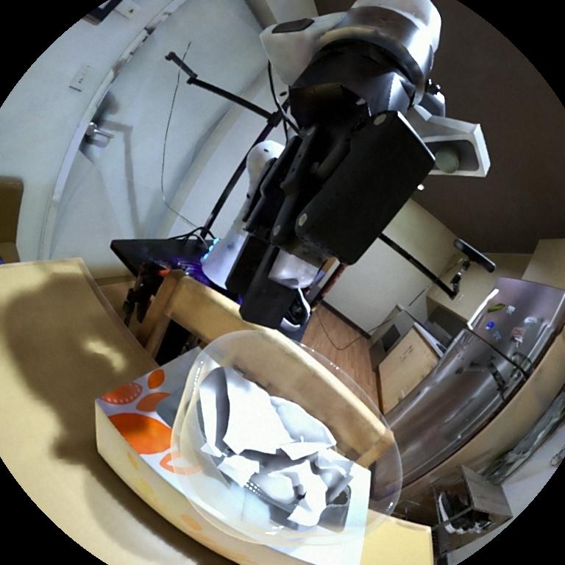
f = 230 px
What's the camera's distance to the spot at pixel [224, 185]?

171.5 centimetres.

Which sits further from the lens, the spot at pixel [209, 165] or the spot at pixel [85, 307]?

The spot at pixel [209, 165].

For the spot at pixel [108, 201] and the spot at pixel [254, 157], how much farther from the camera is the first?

57.3 centimetres.

